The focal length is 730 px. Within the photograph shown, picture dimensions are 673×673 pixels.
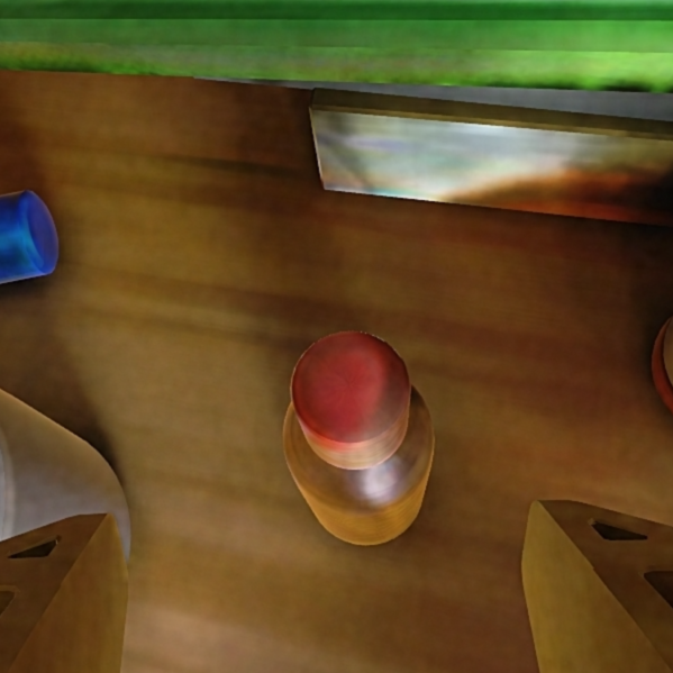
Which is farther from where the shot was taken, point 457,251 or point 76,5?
point 457,251

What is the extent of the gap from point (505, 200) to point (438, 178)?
0.85 inches

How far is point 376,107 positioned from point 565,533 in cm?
13.9

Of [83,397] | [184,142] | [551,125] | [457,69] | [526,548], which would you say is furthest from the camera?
[184,142]

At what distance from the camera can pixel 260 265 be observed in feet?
0.754

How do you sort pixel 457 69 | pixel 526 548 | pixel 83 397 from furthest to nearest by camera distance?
pixel 83 397, pixel 457 69, pixel 526 548

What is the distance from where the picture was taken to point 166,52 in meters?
0.142

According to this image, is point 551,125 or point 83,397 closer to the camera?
point 551,125

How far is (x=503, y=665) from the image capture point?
0.188 m

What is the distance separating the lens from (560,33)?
118mm

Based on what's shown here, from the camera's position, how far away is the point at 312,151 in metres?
0.242

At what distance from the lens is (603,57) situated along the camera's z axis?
0.389ft

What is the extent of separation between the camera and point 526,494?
20.2 cm

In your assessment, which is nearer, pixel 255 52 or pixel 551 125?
pixel 255 52

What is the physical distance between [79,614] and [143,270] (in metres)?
0.168

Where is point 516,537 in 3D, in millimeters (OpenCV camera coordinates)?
(48, 54, 199)

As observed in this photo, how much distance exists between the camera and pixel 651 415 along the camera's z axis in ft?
0.679

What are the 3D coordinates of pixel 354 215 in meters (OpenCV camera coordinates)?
(0.005, -0.038, 0.233)

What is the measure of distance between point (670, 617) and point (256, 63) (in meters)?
0.115

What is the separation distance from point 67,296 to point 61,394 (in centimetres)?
3.3

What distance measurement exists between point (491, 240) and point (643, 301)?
0.150ft

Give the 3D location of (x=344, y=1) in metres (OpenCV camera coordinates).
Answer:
(0.001, -0.057, 0.129)

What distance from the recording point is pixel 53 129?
25.2 centimetres
